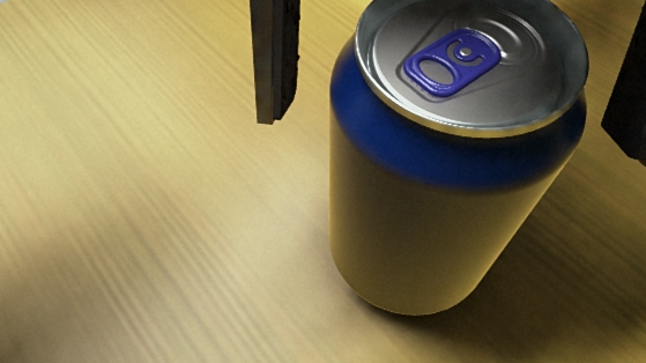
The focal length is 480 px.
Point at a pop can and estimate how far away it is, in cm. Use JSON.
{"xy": [507, 75], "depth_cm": 11.5}
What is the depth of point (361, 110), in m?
0.115
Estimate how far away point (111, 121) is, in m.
0.254
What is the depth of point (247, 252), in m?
0.213
